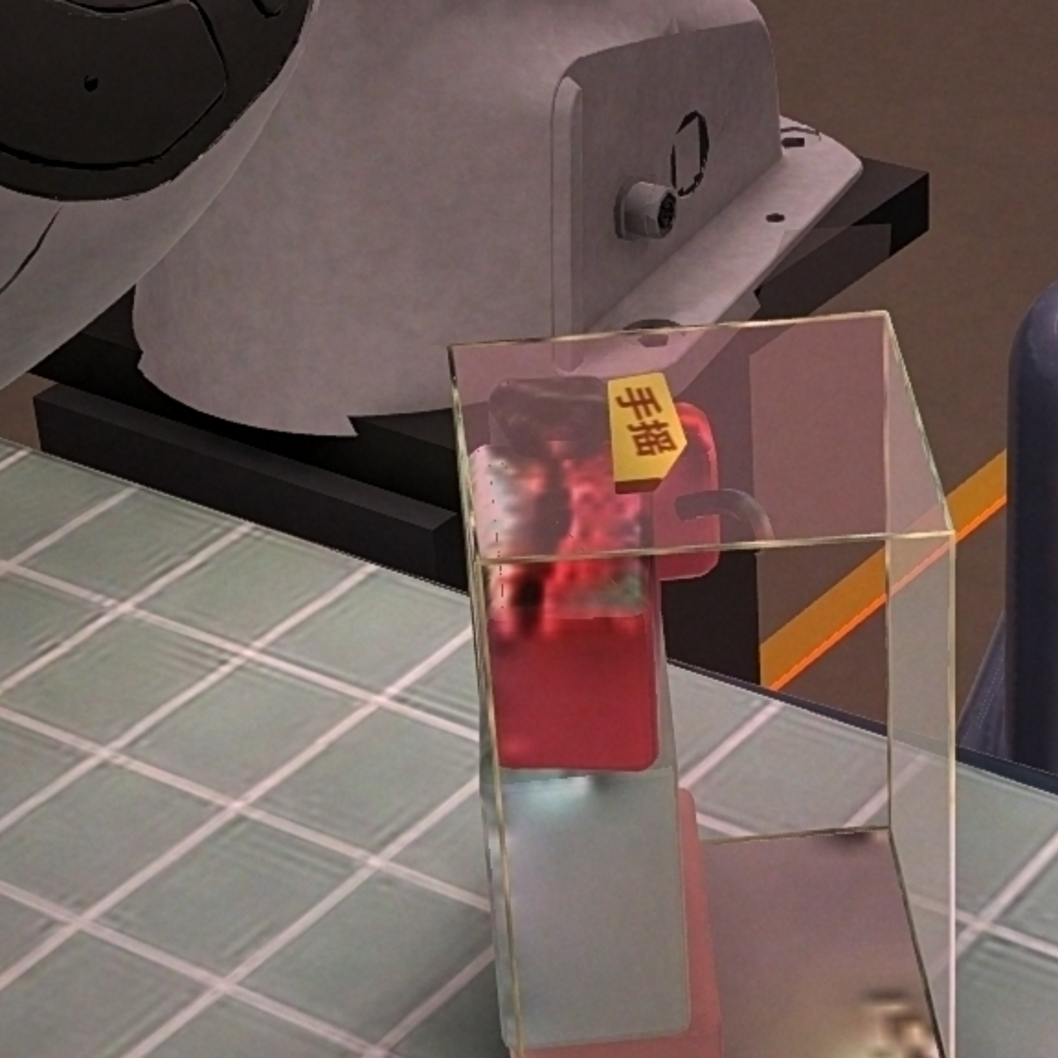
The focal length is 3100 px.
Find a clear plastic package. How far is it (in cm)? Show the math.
Location: (671, 827)
Edge pixels: (476, 672), (954, 637)
Span in the image = sqrt((954 - 476)^2 + (672 - 637)^2) = 479 px
Actual span ≈ 8.1 cm
Distance from the camera = focal length * actual span / span in the image = 3100 * 8.1 / 479 = 52.4 cm
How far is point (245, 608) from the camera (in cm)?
73.8
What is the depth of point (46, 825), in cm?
66.4
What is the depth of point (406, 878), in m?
0.641
